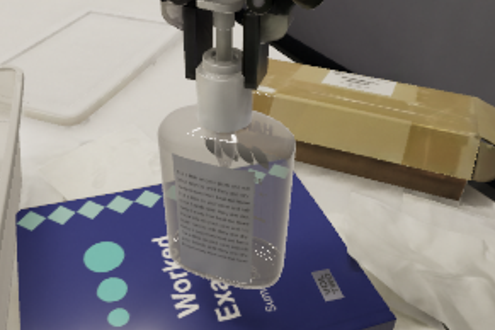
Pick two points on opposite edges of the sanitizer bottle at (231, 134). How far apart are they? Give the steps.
Actual span ≈ 6.6 cm
Opposite edges: (158, 142), (287, 129)
Span in the image = √((287 − 158)² + (142 − 129)²) = 130 px
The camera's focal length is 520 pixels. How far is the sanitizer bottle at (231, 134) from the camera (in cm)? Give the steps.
Distance = focal length × actual span ÷ span in the image = 520 × 6.6 ÷ 130 = 26.4 cm
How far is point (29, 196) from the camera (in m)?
0.510
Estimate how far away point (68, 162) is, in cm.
55.4
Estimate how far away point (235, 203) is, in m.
0.268
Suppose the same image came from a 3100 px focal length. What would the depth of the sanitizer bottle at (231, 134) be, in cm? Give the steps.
Distance = focal length × actual span ÷ span in the image = 3100 × 6.6 ÷ 130 = 157.4 cm
